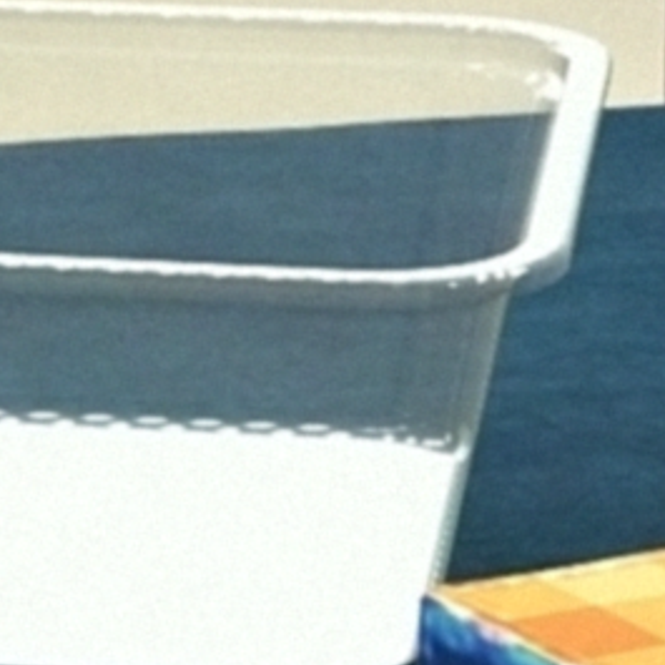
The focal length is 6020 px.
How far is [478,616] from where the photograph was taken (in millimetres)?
568

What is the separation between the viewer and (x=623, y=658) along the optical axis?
1.832 feet

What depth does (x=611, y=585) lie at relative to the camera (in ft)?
1.90

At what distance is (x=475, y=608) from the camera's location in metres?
0.57
